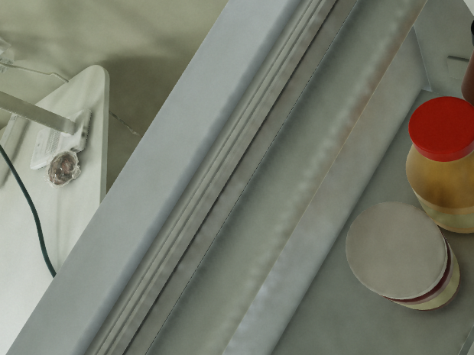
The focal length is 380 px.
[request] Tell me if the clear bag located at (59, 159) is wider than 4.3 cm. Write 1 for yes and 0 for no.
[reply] 1
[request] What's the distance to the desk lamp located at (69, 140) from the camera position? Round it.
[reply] 83 cm
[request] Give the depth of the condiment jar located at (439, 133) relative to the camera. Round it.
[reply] 23 cm
